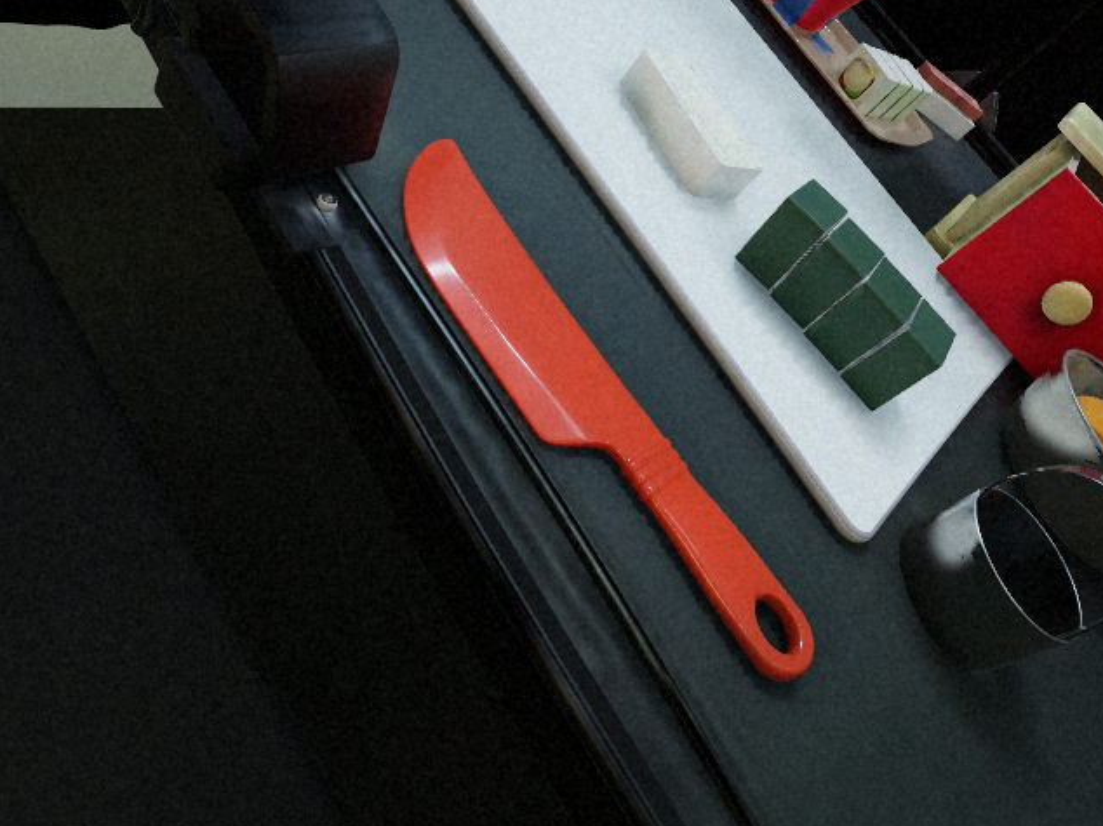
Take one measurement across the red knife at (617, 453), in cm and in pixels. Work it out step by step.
True span ≈ 18.8 cm
Opposite edges: (409, 171), (786, 681)
Span in the image = √((786 - 409)² + (681 - 171)²) = 634 px
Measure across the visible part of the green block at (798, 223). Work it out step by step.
True span ≈ 4.8 cm
Opposite edges: (750, 272), (829, 194)
Span in the image = √((829 - 750)² + (272 - 194)²) = 111 px
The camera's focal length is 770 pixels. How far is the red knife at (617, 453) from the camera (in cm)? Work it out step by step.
Depth = focal length × true span / span in the image = 770 × 18.8 / 634 = 22.8 cm
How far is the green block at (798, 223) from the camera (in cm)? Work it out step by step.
Depth = focal length × true span / span in the image = 770 × 4.8 / 111 = 33.3 cm
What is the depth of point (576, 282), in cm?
26.7
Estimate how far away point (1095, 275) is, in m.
0.43
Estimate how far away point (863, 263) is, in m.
0.31
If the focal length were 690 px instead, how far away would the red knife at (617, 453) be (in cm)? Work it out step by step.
Depth = focal length × true span / span in the image = 690 × 18.8 / 634 = 20.5 cm
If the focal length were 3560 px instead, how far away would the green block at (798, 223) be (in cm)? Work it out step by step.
Depth = focal length × true span / span in the image = 3560 × 4.8 / 111 = 153.9 cm
